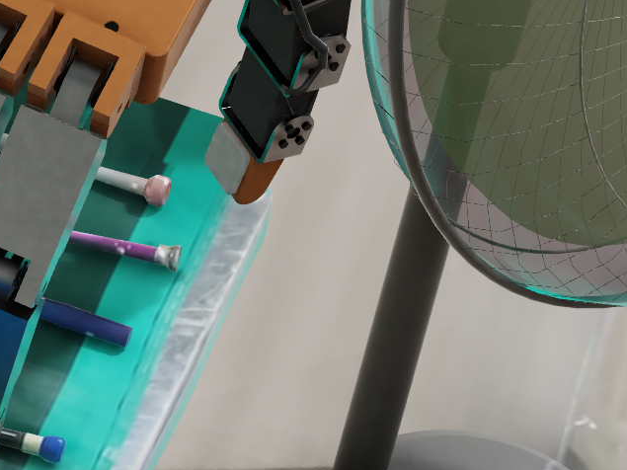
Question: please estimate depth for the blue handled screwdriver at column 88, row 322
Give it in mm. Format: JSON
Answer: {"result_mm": 961}

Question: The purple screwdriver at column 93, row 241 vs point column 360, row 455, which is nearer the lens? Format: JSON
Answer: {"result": "purple screwdriver at column 93, row 241"}

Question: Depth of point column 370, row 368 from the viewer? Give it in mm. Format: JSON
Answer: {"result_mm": 1819}

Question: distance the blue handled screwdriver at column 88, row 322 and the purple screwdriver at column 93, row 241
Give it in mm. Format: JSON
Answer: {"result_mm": 50}

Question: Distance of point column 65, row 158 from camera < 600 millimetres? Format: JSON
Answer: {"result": false}

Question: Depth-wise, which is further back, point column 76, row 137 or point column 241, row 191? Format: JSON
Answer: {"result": "point column 241, row 191"}

